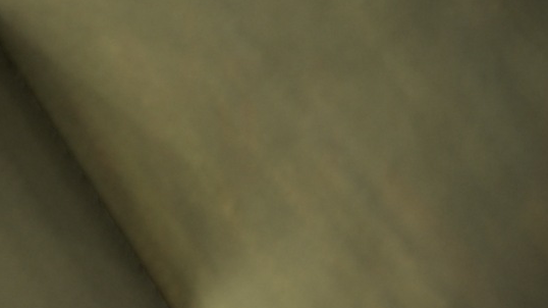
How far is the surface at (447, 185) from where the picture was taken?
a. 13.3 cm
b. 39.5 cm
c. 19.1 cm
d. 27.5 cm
c. 19.1 cm
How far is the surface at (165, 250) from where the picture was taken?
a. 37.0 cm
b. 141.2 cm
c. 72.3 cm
a. 37.0 cm
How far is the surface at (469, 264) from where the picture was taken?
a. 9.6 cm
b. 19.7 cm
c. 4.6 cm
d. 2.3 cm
b. 19.7 cm
